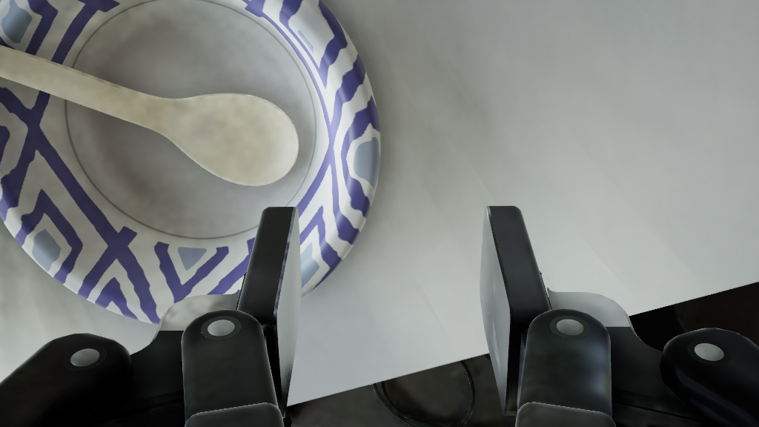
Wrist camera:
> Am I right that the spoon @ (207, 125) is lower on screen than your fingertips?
nope
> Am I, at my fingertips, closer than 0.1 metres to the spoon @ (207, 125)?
nope
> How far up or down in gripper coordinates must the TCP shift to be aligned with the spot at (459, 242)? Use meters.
0.10 metres down
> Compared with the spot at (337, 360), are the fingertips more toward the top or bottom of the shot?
top
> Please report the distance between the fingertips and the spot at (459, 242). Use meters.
0.19 metres
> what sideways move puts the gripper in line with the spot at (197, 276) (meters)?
0.08 metres left
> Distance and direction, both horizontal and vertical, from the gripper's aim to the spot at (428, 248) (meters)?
0.02 metres right / 0.10 metres down
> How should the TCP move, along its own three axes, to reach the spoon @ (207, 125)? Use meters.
0.07 metres left / 0.04 metres down / 0.16 metres forward
